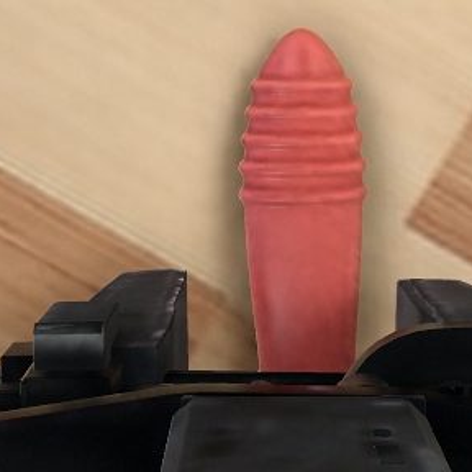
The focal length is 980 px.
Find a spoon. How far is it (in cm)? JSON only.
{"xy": [289, 100], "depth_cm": 18.0}
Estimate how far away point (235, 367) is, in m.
0.204
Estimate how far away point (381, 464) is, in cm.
9.2
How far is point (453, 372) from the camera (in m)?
0.119
